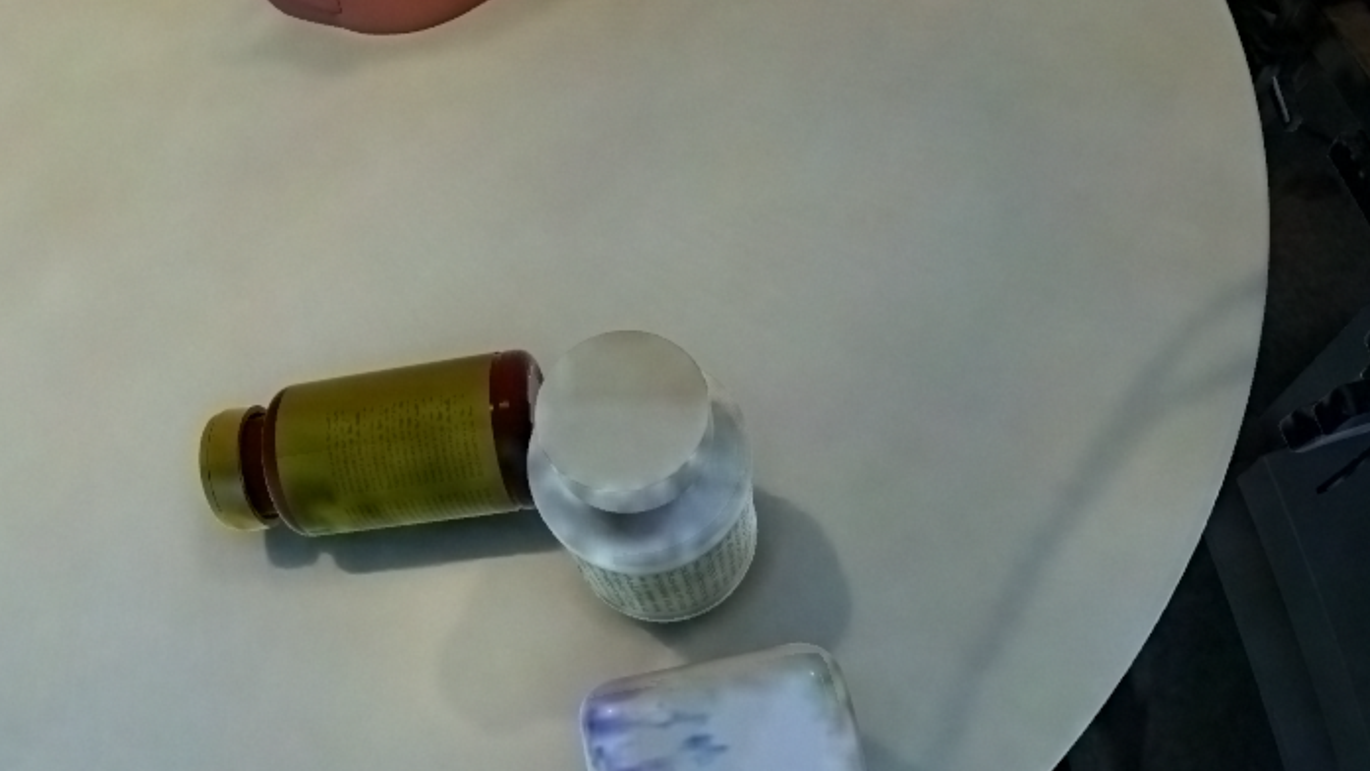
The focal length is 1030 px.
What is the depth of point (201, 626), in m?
0.321
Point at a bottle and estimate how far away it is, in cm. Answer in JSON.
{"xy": [289, 467], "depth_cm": 28.9}
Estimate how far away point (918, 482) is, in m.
0.316
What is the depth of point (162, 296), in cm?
37.7
